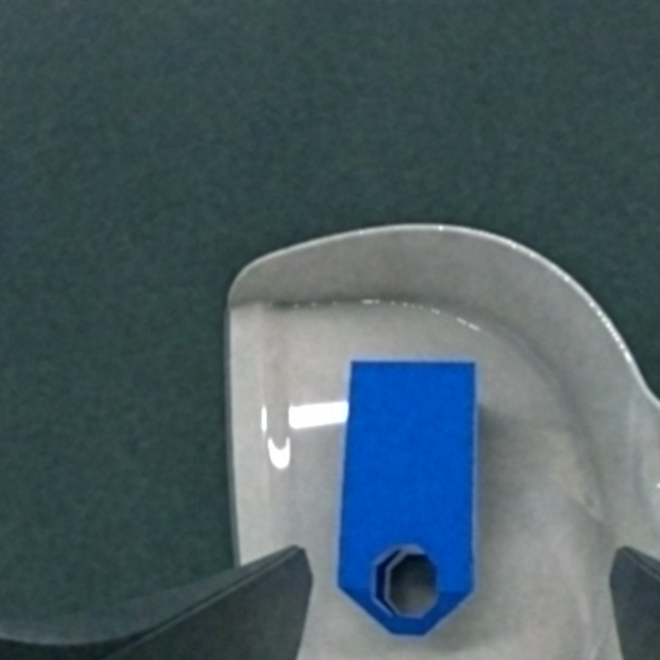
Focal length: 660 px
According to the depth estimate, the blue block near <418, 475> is 21.1 centimeters from the camera.
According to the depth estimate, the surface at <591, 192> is 29.2 centimeters from the camera.
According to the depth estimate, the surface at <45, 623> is 6.6 centimeters from the camera.
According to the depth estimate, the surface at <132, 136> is 36.7 centimeters from the camera.
